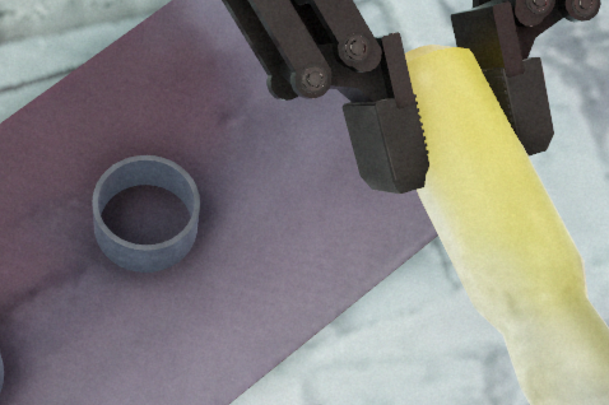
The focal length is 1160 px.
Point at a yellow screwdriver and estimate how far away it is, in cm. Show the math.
Pixel: (539, 331)
Edges: (472, 304), (579, 251)
Apparent size = √((579 − 472)² + (304 − 251)²) = 119 px
Real size ≈ 2.2 cm
Distance from the camera = focal length × real size / apparent size = 1160 × 2.2 / 119 = 21.4 cm
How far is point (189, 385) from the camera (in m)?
0.310
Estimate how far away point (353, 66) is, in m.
0.221
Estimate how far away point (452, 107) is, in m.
0.226
